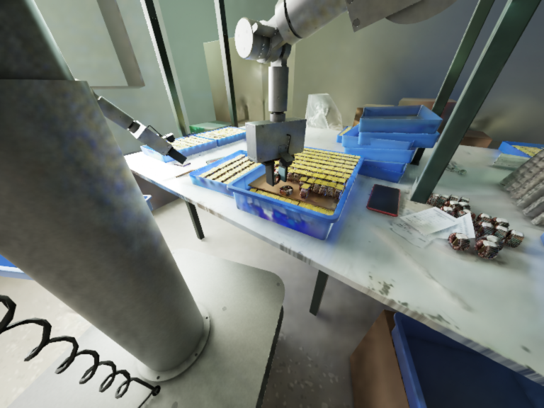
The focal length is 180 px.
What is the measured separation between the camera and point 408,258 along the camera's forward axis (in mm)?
359

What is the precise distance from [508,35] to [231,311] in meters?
0.898

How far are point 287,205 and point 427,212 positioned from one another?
1.231 ft

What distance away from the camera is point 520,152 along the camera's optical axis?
2.561ft

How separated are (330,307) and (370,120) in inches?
36.95

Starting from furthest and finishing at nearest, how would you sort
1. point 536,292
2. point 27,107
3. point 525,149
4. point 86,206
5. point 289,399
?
1. point 525,149
2. point 289,399
3. point 536,292
4. point 86,206
5. point 27,107

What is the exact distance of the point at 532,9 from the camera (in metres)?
0.301

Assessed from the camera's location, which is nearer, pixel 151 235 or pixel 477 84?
pixel 151 235

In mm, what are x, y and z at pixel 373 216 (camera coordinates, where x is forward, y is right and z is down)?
(475, 275, 34)

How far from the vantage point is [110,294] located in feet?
0.850

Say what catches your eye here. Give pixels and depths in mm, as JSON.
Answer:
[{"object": "empty blue tray", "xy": [404, 120], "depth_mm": 558}, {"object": "white paper slips", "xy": [431, 224], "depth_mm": 427}]

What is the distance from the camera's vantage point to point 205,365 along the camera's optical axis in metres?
0.456

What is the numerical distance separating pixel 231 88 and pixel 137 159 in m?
0.790

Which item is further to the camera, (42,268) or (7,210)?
(42,268)

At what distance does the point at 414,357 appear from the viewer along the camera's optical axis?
45.1 centimetres

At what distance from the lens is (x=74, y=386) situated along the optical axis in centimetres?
42.6

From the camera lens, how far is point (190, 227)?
1532mm

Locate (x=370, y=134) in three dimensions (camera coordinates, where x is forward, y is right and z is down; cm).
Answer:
(61.4, 34.2, -24.1)
